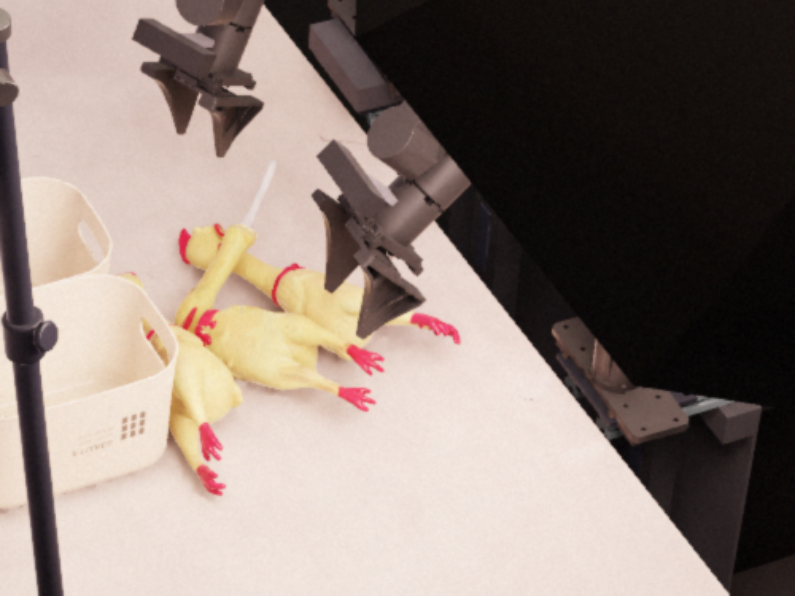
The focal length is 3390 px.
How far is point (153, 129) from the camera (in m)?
4.038
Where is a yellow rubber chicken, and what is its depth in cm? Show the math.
Pixel: (229, 334)
Edge pixels: (279, 389), (298, 314)
Span in the image = √((298 − 279)² + (389 − 314)²) = 77 px
Real span ≈ 8.3 cm
Distance = focal length × real span ÷ span in the image = 3390 × 8.3 ÷ 77 = 365.4 cm
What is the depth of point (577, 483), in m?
3.625
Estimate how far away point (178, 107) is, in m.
3.735
